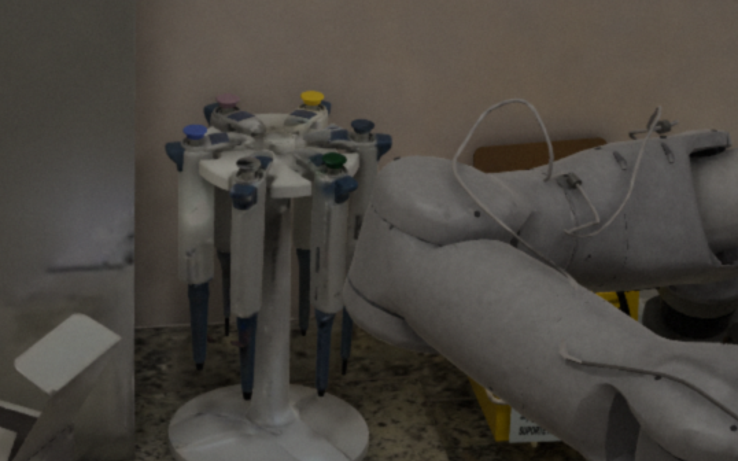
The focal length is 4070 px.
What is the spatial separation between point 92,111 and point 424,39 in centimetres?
31.4

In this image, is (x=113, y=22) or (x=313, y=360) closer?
(x=113, y=22)

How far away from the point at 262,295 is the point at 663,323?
345 mm

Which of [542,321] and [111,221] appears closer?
[542,321]

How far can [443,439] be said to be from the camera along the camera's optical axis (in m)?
3.385

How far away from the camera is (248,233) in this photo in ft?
10.326

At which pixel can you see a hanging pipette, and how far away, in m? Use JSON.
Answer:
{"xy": [192, 238], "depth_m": 3.213}

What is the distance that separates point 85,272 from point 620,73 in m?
0.484

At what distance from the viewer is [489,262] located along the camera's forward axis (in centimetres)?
268.2

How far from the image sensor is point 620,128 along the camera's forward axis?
338.0 cm

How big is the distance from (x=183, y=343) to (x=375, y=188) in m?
0.667

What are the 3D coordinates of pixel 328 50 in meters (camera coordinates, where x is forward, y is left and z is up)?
(3.302, 0.033, 0.147)

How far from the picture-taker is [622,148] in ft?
9.492

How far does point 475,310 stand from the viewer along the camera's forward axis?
2.665 metres

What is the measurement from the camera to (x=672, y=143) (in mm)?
2926

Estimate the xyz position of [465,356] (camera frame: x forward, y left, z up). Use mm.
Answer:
(2676, -64, -83)

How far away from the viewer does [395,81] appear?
3325 millimetres

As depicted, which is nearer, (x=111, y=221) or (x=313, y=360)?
(x=111, y=221)
